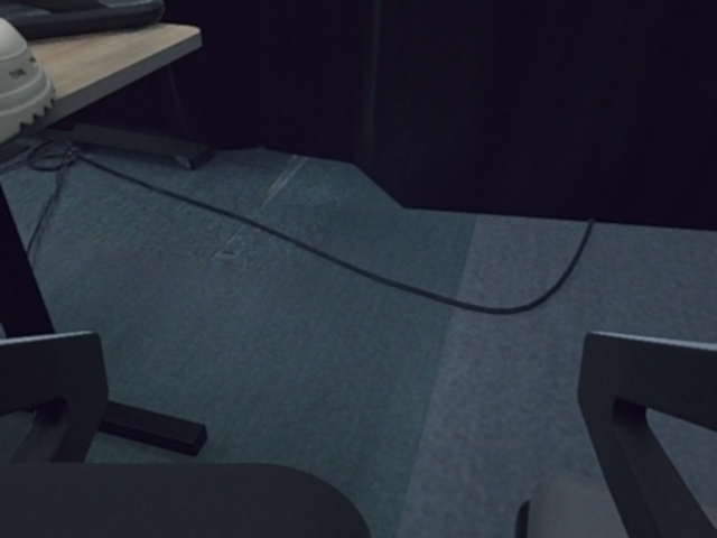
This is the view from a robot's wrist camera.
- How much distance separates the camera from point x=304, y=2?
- Its depth is about 1.59 metres.
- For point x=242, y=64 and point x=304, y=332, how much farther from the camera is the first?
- My estimate is 0.56 metres.
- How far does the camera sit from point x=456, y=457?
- Estimated at 0.95 metres.
